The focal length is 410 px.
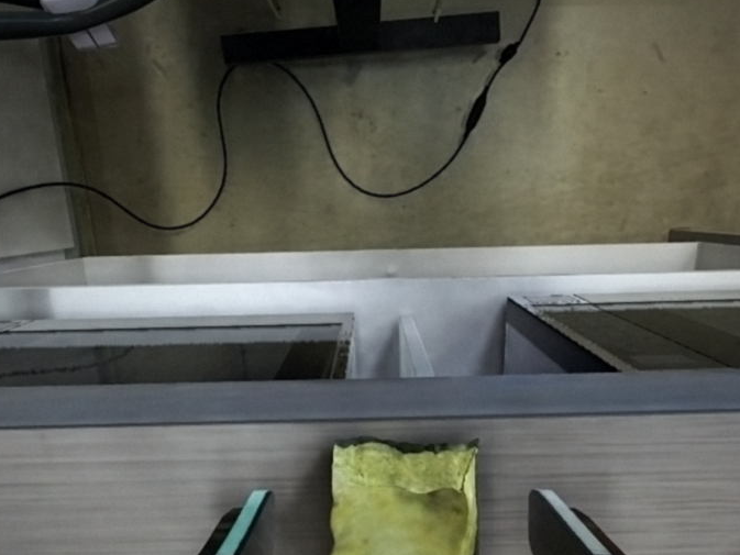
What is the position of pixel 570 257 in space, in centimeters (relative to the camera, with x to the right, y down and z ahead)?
(45.9, -4.4, 93.4)

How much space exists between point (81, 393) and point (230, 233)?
3.025 feet

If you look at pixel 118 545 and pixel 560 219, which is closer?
pixel 118 545

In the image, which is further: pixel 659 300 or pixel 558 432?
pixel 659 300

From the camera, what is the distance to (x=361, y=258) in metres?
0.934

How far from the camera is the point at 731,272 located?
556 millimetres

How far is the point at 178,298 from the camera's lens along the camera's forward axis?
563 mm

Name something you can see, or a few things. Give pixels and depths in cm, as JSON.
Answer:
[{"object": "yellow green sponge", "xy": [397, 548], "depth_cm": 13.7}]

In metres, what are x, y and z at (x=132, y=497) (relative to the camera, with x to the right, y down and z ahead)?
(-0.091, 0.085, 0.154)

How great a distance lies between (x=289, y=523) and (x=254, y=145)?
0.991m

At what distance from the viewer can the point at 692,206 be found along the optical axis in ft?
3.419

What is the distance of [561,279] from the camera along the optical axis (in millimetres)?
558

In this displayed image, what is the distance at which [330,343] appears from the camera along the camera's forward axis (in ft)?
1.428

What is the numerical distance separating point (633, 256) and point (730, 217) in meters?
0.355

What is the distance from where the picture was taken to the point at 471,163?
1.025 m

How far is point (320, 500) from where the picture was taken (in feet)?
0.507

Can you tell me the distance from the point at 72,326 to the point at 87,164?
69.4cm

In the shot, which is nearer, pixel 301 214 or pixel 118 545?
pixel 118 545
